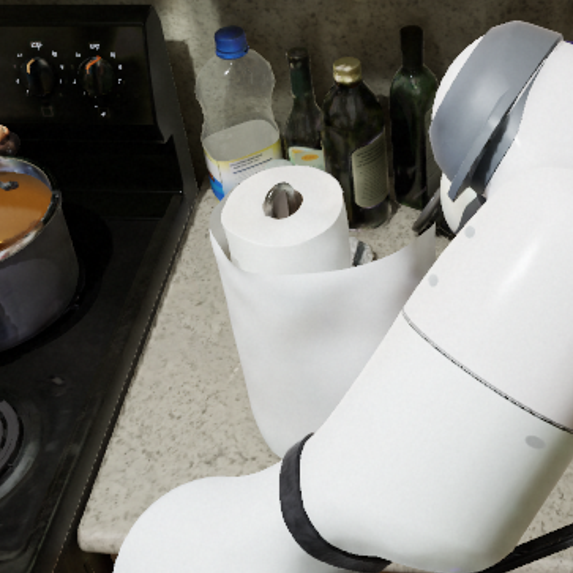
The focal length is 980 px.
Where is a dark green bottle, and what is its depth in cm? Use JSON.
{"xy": [365, 174], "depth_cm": 129.3}
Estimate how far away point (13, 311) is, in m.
1.124
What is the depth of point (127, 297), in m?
1.229
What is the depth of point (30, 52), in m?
1.241
